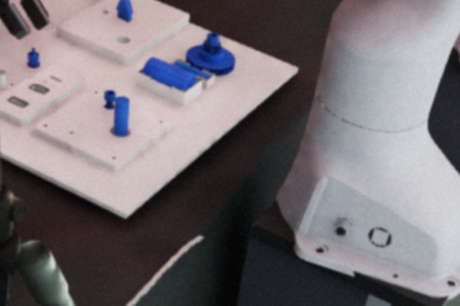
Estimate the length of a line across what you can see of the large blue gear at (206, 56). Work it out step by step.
Actual span ≈ 6.4 cm
Opposite edges: (188, 49), (234, 67)
Apparent span = √((234 − 188)² + (67 − 49)²) = 49 px
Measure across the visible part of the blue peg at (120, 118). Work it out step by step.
Actual span ≈ 4.4 cm
Opposite edges: (120, 136), (122, 96)
Apparent span = √((122 − 120)² + (136 − 96)²) = 40 px
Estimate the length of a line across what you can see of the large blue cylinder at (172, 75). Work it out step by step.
Actual span ≈ 6.2 cm
Opposite edges: (145, 64), (193, 85)
Apparent span = √((193 − 145)² + (85 − 64)²) = 52 px
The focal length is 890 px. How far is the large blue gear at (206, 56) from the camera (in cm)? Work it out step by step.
Depth = focal length × actual span ÷ apparent span = 890 × 6.4 ÷ 49 = 116.2 cm
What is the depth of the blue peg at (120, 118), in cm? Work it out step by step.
Depth = focal length × actual span ÷ apparent span = 890 × 4.4 ÷ 40 = 97.9 cm
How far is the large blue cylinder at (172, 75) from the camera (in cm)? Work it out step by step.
Depth = focal length × actual span ÷ apparent span = 890 × 6.2 ÷ 52 = 106.1 cm
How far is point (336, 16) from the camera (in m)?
0.795
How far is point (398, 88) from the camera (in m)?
0.782
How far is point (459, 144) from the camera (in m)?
1.328
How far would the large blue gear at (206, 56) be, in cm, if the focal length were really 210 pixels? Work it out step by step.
Depth = focal length × actual span ÷ apparent span = 210 × 6.4 ÷ 49 = 27.4 cm
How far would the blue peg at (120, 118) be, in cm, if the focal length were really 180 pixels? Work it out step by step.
Depth = focal length × actual span ÷ apparent span = 180 × 4.4 ÷ 40 = 19.8 cm
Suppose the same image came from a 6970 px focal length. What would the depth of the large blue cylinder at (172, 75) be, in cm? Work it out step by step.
Depth = focal length × actual span ÷ apparent span = 6970 × 6.2 ÷ 52 = 831.0 cm
